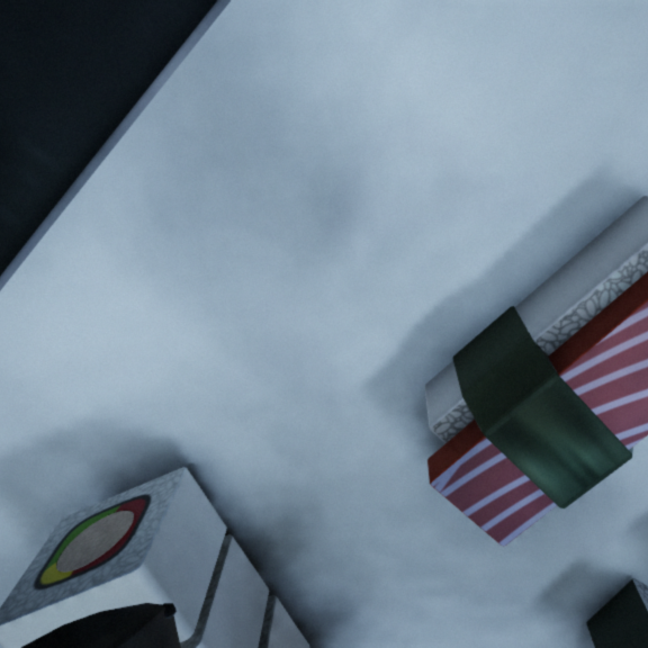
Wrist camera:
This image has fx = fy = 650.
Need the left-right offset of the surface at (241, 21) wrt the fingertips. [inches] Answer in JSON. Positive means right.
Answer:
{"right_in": -1.4}
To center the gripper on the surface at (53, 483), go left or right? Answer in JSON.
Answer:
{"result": "left"}
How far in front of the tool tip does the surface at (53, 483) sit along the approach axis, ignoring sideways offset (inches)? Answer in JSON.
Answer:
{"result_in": 3.6}
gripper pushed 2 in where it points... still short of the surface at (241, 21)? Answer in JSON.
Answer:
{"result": true}
